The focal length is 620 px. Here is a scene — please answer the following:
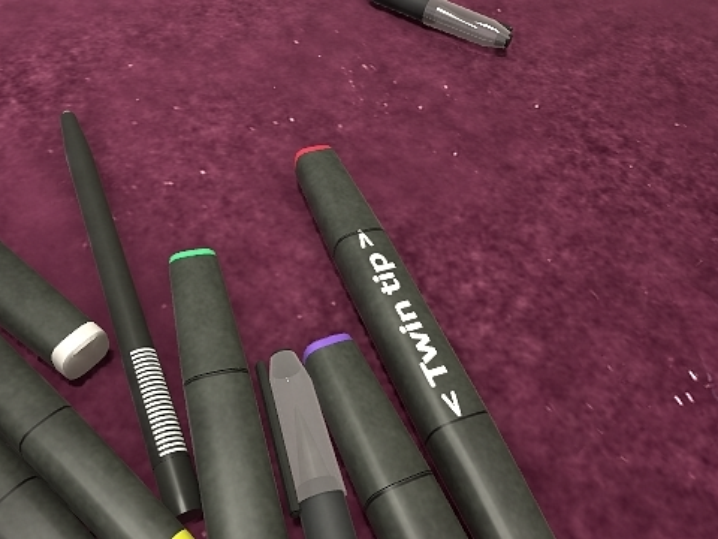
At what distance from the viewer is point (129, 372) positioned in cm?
14.5

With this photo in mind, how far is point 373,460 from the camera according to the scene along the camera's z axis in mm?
133

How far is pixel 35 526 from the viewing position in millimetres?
116

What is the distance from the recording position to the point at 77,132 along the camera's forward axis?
0.634 feet

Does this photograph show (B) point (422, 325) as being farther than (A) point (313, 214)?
No

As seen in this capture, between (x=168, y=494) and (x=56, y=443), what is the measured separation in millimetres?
25

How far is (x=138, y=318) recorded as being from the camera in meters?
0.154

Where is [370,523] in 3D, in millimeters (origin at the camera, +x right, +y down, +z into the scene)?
(2, 55, 135)

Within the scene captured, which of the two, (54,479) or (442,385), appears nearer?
(54,479)

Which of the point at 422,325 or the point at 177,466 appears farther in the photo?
the point at 422,325

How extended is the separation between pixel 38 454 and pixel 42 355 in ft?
0.096

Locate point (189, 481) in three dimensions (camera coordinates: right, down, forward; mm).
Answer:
(-36, 45, 131)

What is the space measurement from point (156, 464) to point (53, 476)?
21 mm

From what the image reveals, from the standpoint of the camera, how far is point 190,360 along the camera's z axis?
143 mm

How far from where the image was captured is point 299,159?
0.632ft

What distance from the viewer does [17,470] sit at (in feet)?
0.401

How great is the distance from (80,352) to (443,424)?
86mm

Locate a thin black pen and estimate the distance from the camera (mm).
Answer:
(89,186), 179 mm
